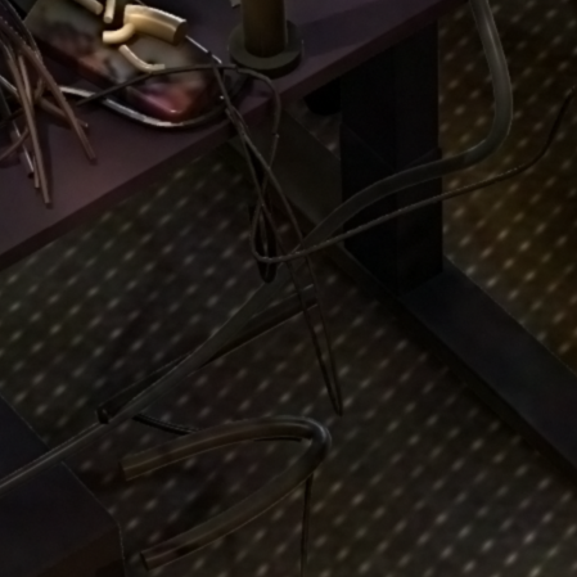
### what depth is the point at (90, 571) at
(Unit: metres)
approx. 2.5 metres

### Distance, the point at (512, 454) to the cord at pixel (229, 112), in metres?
approx. 0.8 metres

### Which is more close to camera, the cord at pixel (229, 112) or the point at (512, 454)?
the cord at pixel (229, 112)

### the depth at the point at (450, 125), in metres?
approx. 3.0 metres

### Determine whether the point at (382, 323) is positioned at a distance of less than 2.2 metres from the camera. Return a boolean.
false

